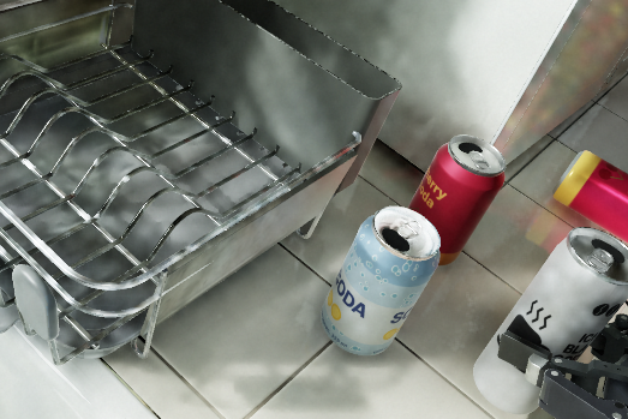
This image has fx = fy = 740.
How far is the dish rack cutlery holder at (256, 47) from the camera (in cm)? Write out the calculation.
Physical size ≈ 12.4 cm
Opposite edges: (217, 112), (283, 7)
Size in pixels = √((283 − 217)² + (112 − 7)²) = 124 px
Depth = focal length × physical size ÷ size in pixels = 740 × 12.4 ÷ 124 = 74.0 cm
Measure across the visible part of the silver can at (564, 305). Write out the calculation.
Physical size ≈ 15.9 cm
Opposite edges: (487, 400), (618, 240)
Size in pixels = √((618 − 487)² + (400 − 240)²) = 207 px
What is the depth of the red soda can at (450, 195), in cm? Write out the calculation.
Physical size ≈ 6.5 cm
Opposite edges: (422, 178), (483, 215)
Size in pixels = √((483 − 422)² + (215 − 178)²) = 71 px
Depth = focal length × physical size ÷ size in pixels = 740 × 6.5 ÷ 71 = 67.7 cm
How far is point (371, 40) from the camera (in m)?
0.79
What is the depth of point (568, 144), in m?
0.97
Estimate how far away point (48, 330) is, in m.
0.45
